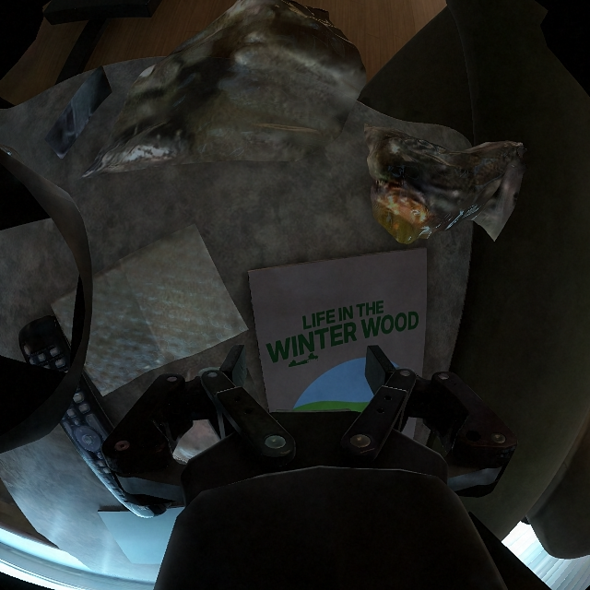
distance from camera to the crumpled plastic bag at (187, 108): 0.147 m
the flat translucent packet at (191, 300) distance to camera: 0.186 m
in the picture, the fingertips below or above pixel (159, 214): Below
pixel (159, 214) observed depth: 0.176 m
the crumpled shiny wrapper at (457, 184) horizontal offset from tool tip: 0.115 m right
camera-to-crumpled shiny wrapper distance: 0.179 m
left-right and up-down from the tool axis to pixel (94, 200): 0.150 m left, 0.107 m up
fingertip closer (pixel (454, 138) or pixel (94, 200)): Pixel (94, 200)
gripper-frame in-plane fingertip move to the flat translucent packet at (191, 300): 0.078 m left, 0.031 m up
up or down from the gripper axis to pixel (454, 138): Up
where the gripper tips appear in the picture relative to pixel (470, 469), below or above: Above
